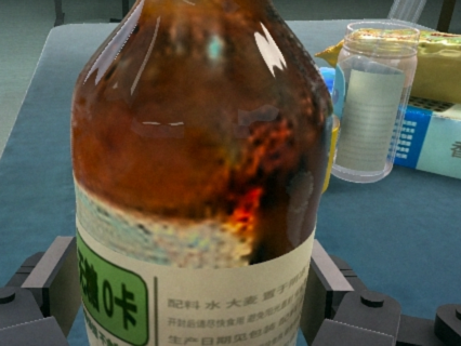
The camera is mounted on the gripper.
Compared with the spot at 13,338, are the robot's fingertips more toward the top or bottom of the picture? top
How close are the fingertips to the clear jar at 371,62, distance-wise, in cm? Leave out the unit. 24.9
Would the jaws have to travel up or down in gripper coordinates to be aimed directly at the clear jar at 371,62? up
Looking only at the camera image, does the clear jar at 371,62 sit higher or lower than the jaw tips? higher
